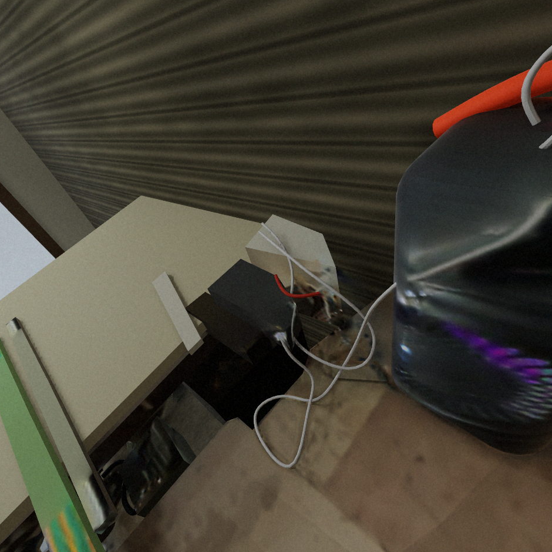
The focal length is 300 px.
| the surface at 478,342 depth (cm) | 29.4 |
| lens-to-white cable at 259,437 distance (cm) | 48.4 |
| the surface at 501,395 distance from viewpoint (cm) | 31.9 |
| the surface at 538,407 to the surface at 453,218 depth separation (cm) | 6.2 |
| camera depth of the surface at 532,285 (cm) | 22.3 |
